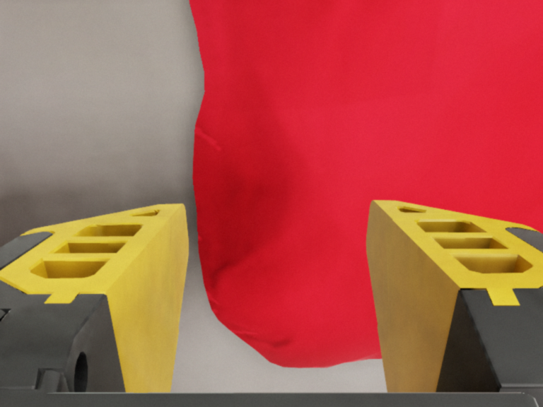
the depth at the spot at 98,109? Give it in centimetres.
17 cm
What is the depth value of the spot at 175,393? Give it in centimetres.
7 cm
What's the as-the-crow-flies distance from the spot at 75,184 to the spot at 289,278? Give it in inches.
3 in
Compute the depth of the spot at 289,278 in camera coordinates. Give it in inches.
8 in
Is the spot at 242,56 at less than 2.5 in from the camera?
no
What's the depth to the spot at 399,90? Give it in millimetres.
164 mm
